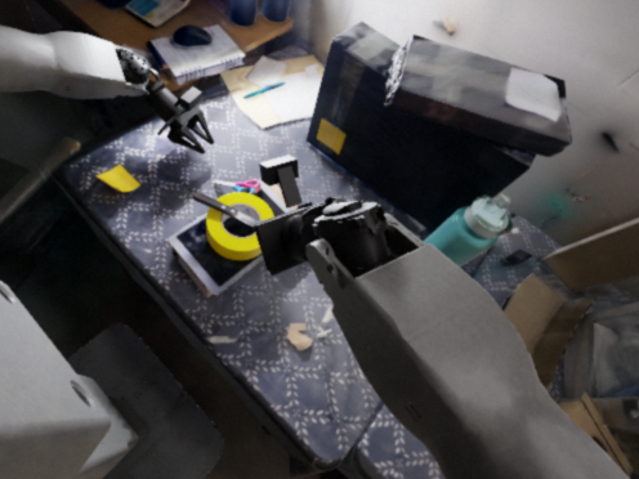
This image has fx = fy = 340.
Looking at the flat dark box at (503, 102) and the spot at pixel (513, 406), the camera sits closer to the spot at pixel (513, 406).
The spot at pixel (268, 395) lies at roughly 25.2 inches from the camera.
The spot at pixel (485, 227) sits 24.8 inches from the camera.
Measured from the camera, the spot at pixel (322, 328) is 28.3 inches away.
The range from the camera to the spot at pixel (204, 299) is 26.8 inches.
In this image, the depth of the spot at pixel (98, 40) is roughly 23.3 inches.
